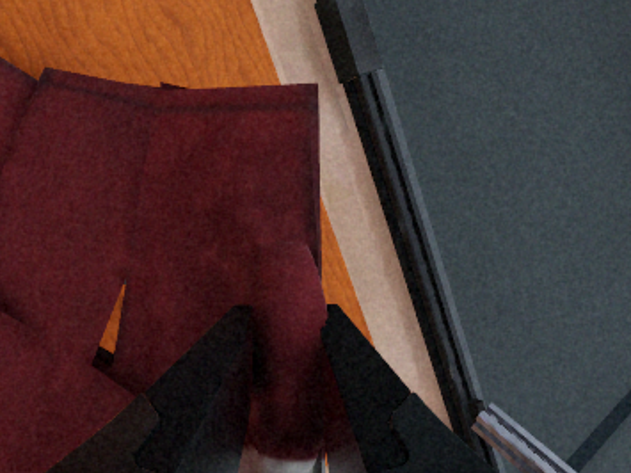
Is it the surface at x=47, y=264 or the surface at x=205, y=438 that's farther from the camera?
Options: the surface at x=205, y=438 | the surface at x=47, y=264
the surface at x=47, y=264
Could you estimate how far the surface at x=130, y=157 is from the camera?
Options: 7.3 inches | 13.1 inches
7.3 inches
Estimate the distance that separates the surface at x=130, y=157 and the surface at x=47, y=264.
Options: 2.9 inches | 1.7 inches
1.7 inches
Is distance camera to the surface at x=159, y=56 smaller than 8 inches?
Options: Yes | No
No
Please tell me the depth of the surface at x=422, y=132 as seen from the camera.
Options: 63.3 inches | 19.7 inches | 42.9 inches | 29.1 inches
63.3 inches
